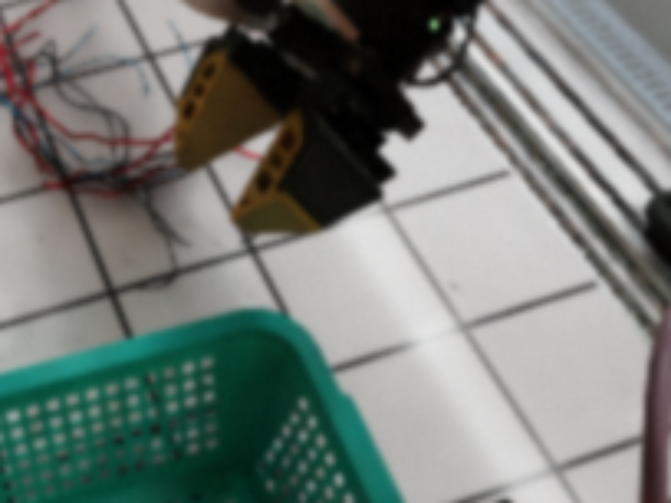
Question: Tell me how far into the scene the point at x=87, y=175 sits, measured from the camera.
Answer: Roughly 712 millimeters

Question: What's the depth to the point at x=307, y=304?
Answer: Roughly 699 millimeters

Question: The point at x=583, y=475 and the point at x=419, y=205: which of them is farther from the lens?
Answer: The point at x=419, y=205

Question: How far is the point at x=172, y=267 from where the picture was taken?
Answer: Roughly 700 millimeters

Question: What's the camera's distance to the point at x=350, y=340?
Answer: Roughly 688 millimeters

Question: how far away is the point at x=560, y=304 from the camera in this shot
Answer: Roughly 727 millimeters

Question: Measure the point at x=172, y=267 to the point at x=350, y=340, straight line.
Answer: Roughly 123 millimeters

